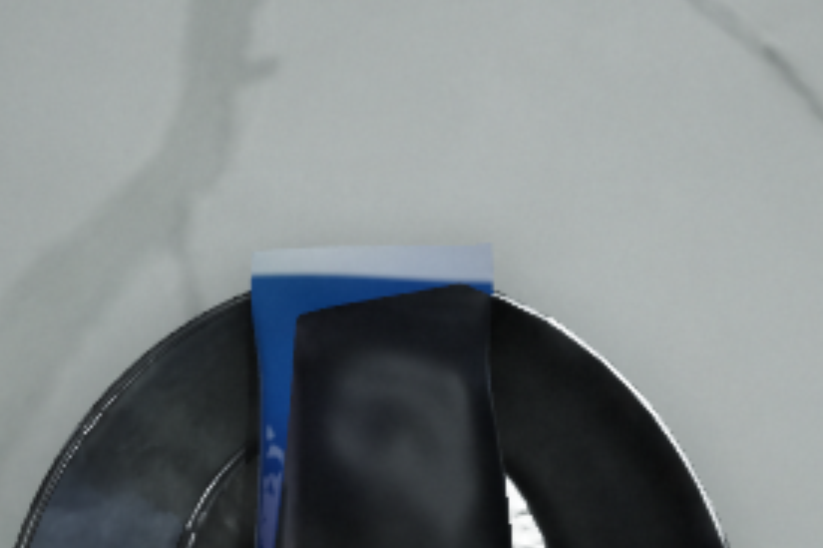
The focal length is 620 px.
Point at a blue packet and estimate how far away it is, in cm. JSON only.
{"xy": [405, 375], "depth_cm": 11.2}
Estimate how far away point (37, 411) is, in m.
0.147
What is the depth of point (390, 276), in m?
0.121
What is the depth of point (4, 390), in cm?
14.9
